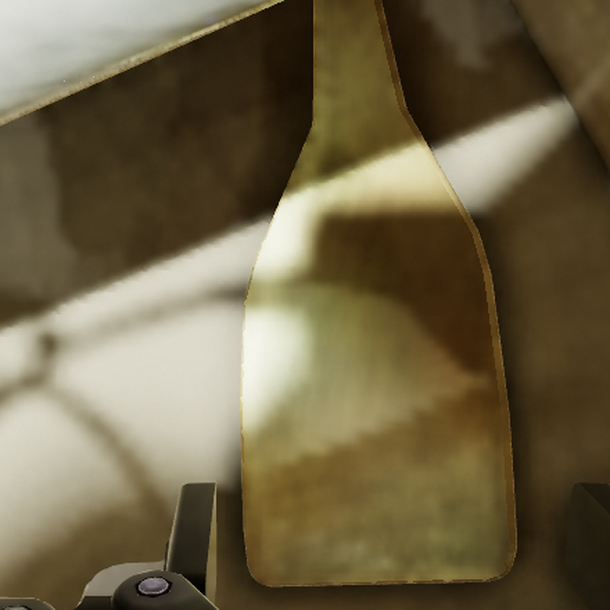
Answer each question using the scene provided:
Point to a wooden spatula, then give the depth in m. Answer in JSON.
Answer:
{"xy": [394, 383], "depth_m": 0.177}

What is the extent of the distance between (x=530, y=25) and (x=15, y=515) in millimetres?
187

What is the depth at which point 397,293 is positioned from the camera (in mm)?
182

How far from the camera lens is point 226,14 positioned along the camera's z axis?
86 mm

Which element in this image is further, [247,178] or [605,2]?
[247,178]

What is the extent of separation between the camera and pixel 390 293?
182 millimetres

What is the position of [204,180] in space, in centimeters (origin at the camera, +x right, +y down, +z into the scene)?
(-2.8, -3.5, 21.4)

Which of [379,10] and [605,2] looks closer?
[605,2]

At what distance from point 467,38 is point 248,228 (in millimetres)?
80

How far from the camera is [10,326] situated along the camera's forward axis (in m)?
0.210

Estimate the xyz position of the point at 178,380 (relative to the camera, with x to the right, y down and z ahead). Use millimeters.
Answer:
(-33, 20, 198)

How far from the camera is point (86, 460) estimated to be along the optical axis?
19.5cm

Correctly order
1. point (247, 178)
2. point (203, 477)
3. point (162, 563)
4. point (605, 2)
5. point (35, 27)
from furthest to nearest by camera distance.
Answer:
1. point (247, 178)
2. point (203, 477)
3. point (605, 2)
4. point (162, 563)
5. point (35, 27)

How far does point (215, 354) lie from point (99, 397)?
0.033 m

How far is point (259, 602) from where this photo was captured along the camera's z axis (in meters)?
0.178

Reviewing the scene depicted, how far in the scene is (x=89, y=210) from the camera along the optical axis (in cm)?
21.8

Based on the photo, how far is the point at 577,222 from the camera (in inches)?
7.62
